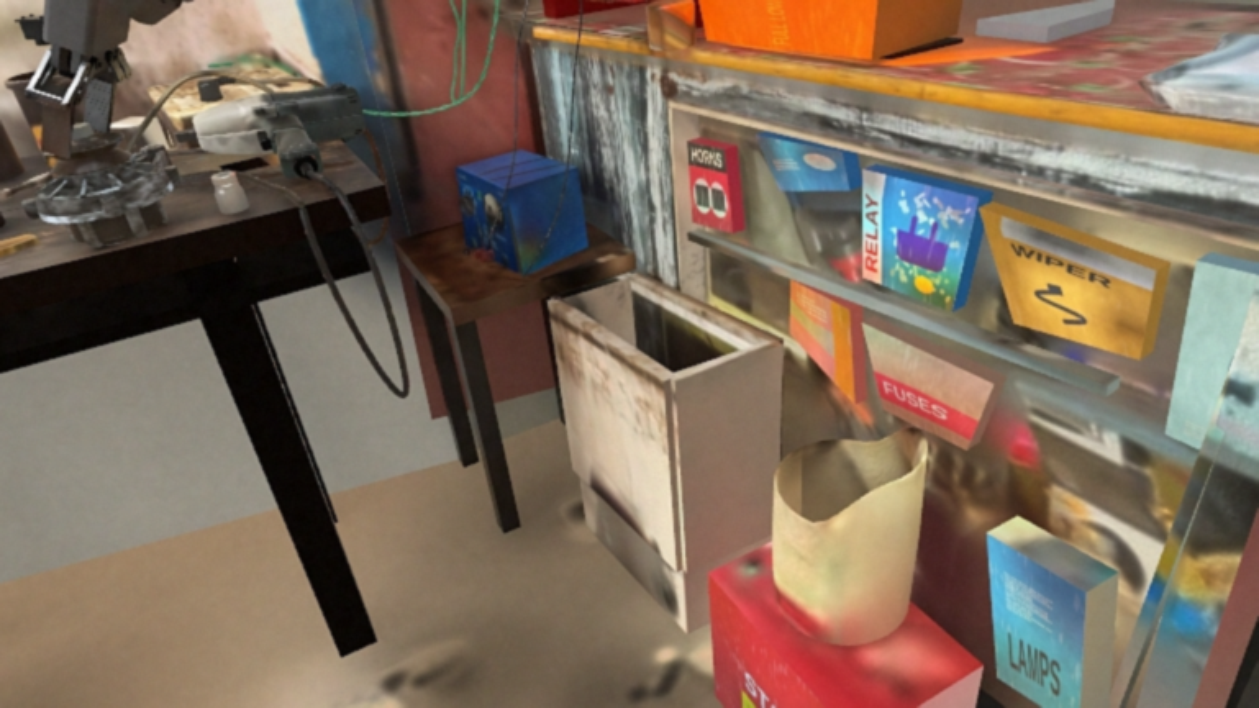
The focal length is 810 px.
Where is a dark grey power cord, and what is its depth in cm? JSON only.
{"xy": [400, 348], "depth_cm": 97.1}
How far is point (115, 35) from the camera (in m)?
0.784
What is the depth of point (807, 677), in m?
0.901
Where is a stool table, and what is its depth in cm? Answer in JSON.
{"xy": [451, 292], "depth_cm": 123.8}
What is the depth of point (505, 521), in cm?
149.8
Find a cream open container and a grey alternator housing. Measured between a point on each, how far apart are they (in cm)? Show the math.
Cream open container: pixel (817, 535), depth ≈ 84.9 cm
Grey alternator housing: pixel (125, 213), depth ≈ 82.6 cm
Offset in the image plane ≈ 78.9 cm
Depth offset = 84.9 - 82.6 = 2.3 cm
Total distance = √(offset in the image plane² + depth offset²) = √(78.9² + 2.3²) = 78.9 cm
